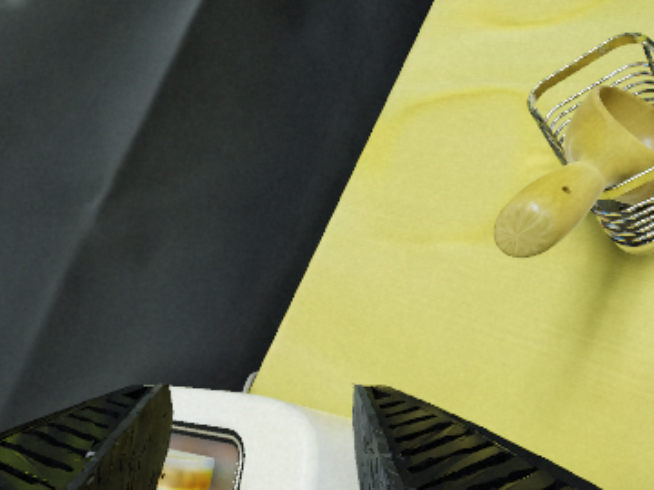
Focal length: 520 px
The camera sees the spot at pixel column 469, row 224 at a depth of 18.5 inches.
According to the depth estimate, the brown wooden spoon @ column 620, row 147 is 11.8 inches from the camera.
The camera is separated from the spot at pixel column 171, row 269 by 23.4 inches.
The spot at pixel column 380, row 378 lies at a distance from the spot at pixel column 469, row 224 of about 6.2 inches.
